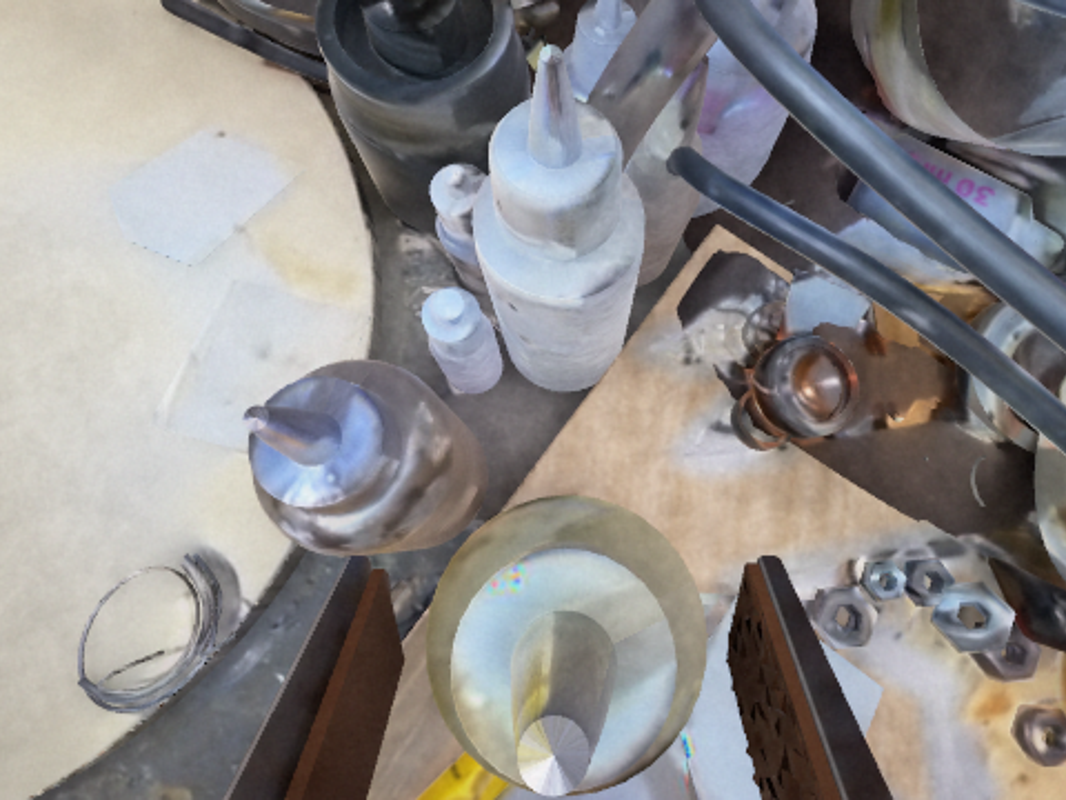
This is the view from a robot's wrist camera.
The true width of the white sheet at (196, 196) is 5.8 cm.
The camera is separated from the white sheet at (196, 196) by 24.0 cm.
